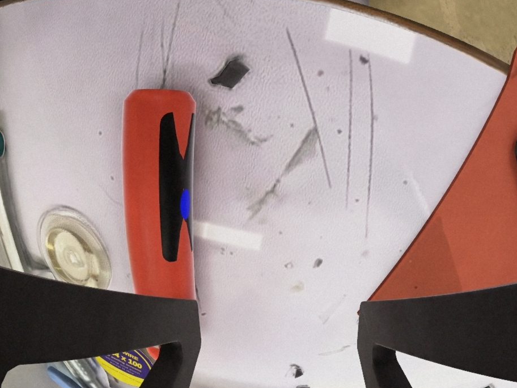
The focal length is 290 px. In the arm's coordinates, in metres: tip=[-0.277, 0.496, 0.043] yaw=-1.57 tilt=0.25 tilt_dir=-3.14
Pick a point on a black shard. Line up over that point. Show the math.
Black shard: at (235, 72)
Where the gripper would land: (282, 242)
Offset right in the image ≈ -0.019 m
Offset up in the image ≈ 0.073 m
Image right, in the arm's axes = (cos(yaw), sin(yaw)) = (cos(-1.57), sin(-1.57)) = (0.001, -1.000)
Image up, in the arm's axes = (-sin(yaw), cos(yaw)) = (1.000, 0.001)
Move = offset right × image right + offset up × image up = -0.019 × (0.001, -1.000) + 0.073 × (1.000, 0.001) = (0.073, 0.019) m
New position = tip + move = (-0.277, 0.496) + (0.073, 0.019) = (-0.204, 0.515) m
Length of the move = √(0.073² + 0.019²) = 0.075 m
Already lined up (within 0.02 m)? 0.075 ≥ 0.02, so no
